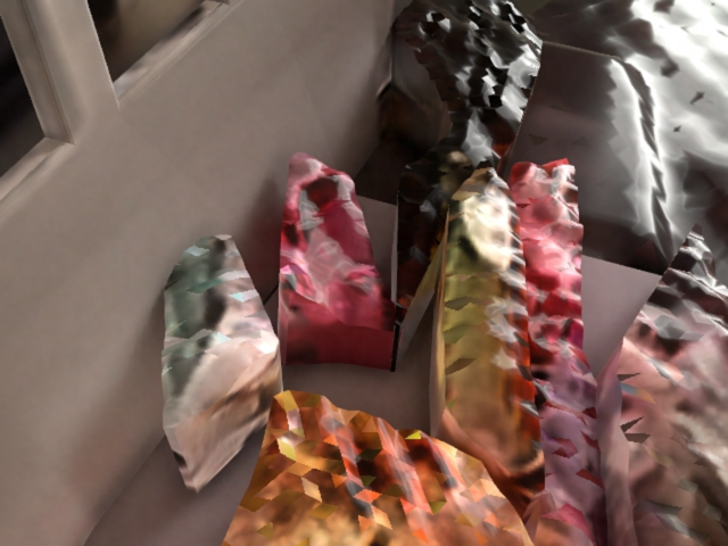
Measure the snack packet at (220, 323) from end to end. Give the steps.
Real size ≈ 7.6 cm
Endpoints: (218, 235), (224, 466)
Size in the image = √((224 − 218)² + (466 − 235)²) = 231 px
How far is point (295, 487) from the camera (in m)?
0.179
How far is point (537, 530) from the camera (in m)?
0.204
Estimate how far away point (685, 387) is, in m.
0.216
